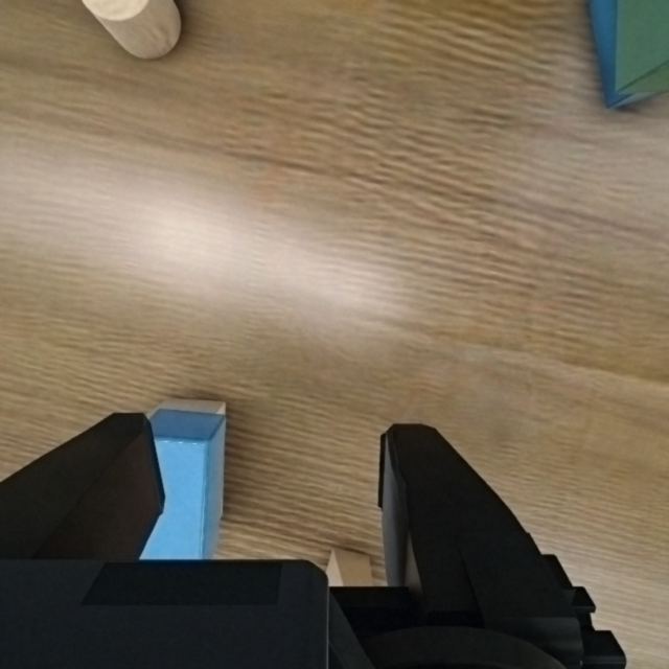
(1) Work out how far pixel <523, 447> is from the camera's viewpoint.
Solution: 224 millimeters
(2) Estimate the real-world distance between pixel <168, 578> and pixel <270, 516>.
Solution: 219 millimeters
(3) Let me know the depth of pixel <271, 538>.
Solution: 231 millimeters
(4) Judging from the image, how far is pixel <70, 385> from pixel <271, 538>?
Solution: 131 millimeters
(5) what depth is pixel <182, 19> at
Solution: 192 millimeters
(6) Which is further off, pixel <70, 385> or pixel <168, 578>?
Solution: Pixel <70, 385>
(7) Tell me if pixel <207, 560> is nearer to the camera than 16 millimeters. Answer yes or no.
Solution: No
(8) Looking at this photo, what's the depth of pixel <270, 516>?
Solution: 229 millimeters
